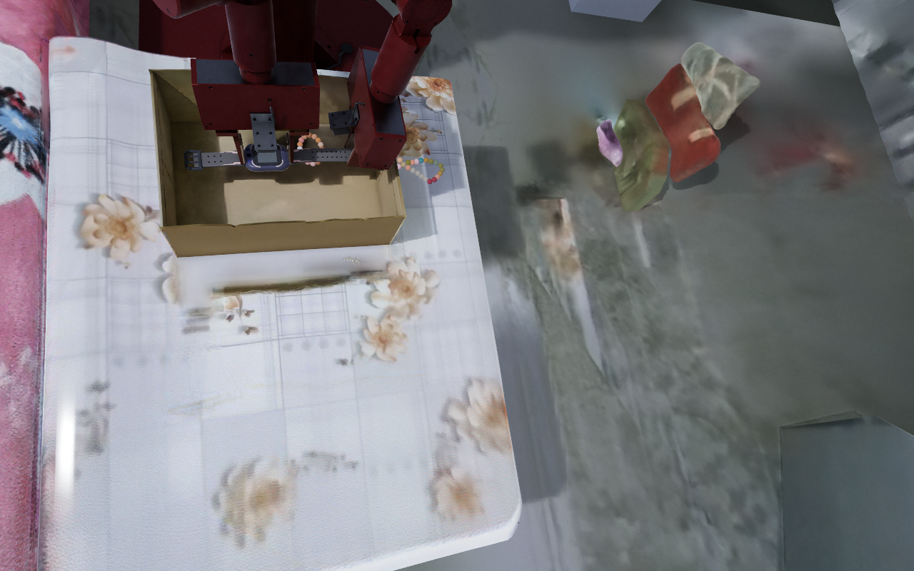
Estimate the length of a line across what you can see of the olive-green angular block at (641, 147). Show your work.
Real span ≈ 34.6 cm
Opposite edges: (641, 99), (641, 207)
Span in pixels = 207 - 99 = 108 px
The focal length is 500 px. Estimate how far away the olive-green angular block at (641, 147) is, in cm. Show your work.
Distance from the camera = focal length · real span / span in pixels = 500 · 34.6 / 108 = 160.2 cm
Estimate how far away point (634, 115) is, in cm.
156.7
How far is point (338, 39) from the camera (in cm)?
118.6
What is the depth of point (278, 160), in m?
0.724
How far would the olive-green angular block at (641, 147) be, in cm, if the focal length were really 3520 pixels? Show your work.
Distance from the camera = focal length · real span / span in pixels = 3520 · 34.6 / 108 = 1127.7 cm
